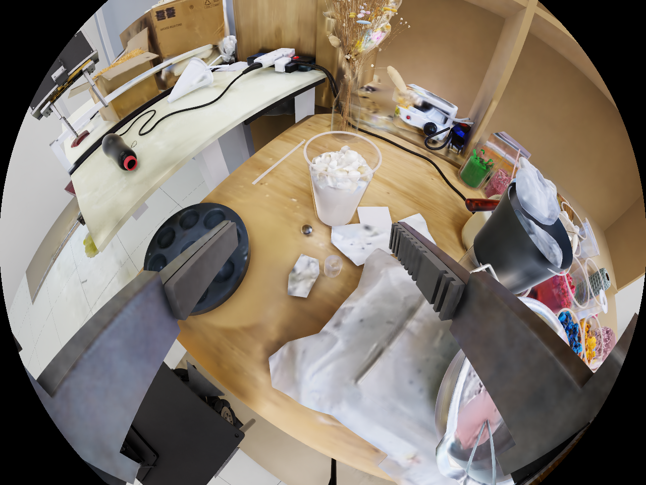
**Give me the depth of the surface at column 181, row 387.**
46 centimeters.

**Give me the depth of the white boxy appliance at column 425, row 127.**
43 centimeters.

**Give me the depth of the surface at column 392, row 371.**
13 centimeters.

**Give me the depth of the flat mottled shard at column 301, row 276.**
29 centimeters.

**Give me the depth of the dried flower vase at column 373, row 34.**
25 centimeters.

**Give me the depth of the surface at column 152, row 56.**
29 centimeters.

